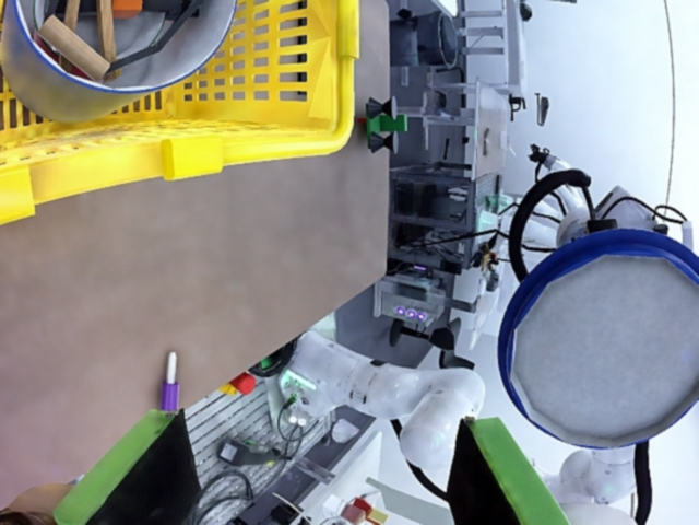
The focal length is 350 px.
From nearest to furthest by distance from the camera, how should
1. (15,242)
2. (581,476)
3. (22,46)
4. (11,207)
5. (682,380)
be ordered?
(11,207) < (22,46) < (682,380) < (15,242) < (581,476)

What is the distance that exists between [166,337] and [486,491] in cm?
38.0

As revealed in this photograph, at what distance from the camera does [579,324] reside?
0.177 m

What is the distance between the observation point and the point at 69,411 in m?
0.246

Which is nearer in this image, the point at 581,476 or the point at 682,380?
the point at 682,380

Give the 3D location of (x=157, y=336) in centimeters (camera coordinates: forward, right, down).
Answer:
(33.5, -20.9, 8.1)

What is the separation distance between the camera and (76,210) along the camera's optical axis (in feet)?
0.784

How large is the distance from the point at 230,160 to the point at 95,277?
0.218 metres

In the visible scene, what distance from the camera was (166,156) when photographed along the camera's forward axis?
5.16 inches

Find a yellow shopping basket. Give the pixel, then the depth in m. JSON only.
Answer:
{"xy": [299, 127], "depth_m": 0.240}

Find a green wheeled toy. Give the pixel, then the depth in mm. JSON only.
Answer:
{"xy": [379, 125], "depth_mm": 617}

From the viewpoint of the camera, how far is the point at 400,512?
0.838m

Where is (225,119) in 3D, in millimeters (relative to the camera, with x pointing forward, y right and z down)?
(267, -106, -121)

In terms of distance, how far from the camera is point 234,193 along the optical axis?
393mm

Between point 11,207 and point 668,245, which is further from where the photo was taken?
point 668,245

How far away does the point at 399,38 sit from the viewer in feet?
4.789

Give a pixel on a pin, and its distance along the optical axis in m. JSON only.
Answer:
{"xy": [167, 395], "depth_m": 0.335}

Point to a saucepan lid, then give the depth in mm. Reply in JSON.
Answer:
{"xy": [578, 350], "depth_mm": 181}

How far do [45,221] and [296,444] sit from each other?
0.814 metres

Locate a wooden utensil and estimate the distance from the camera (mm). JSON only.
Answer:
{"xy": [108, 36], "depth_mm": 150}

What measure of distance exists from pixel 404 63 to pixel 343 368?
157.4cm

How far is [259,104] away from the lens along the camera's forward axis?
0.253m
